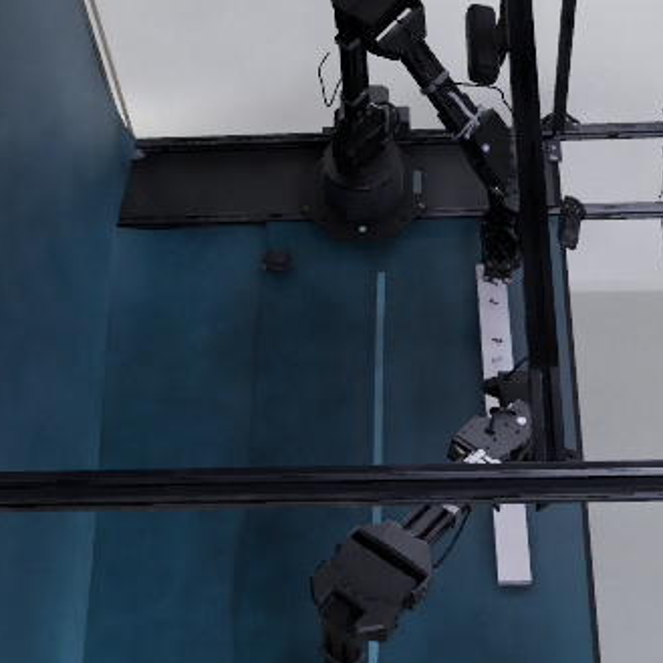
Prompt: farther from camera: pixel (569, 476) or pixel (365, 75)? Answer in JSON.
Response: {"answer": "pixel (365, 75)"}

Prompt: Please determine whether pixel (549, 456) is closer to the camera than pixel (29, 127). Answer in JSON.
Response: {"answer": true}

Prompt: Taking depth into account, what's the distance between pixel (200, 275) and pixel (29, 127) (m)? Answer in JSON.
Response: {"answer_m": 0.47}

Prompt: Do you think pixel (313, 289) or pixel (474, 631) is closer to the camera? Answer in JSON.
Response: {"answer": "pixel (474, 631)"}

